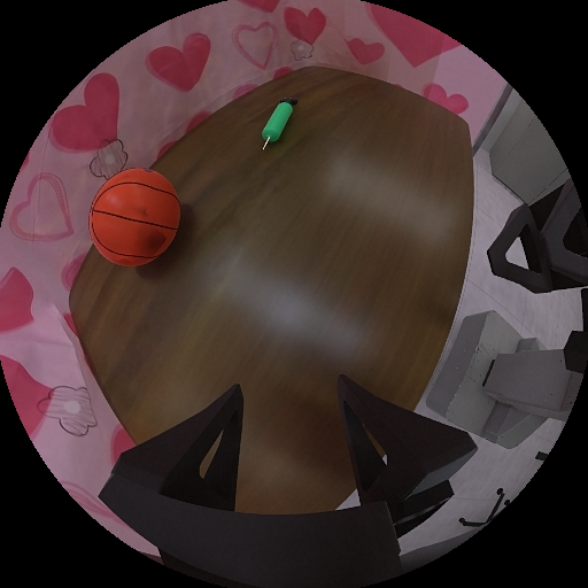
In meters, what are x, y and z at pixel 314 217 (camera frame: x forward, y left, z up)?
(0.234, -0.024, 0.090)

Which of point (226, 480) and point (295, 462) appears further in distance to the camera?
point (295, 462)

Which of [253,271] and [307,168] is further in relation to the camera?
[307,168]

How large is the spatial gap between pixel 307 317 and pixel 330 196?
0.496 feet

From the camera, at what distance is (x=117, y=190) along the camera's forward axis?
14.0 cm

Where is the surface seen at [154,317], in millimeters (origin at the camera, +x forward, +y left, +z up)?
(235, 188, -32)

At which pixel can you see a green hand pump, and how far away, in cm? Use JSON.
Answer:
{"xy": [270, 132], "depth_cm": 25.3}

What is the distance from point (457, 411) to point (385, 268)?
0.792m

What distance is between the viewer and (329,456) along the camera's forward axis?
0.173 m

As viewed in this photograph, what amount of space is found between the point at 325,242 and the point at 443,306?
0.507 feet

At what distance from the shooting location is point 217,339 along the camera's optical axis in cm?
21.7

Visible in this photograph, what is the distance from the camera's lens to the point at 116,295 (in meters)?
0.255

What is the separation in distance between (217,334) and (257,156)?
0.266m

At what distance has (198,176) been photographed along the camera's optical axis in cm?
28.1

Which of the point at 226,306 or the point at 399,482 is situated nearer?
the point at 399,482

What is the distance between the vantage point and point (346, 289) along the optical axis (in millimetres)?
211

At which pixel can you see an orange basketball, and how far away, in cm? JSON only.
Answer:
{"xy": [131, 203], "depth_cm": 15.1}

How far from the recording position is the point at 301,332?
0.680ft

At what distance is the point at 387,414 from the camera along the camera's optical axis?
0.182 feet
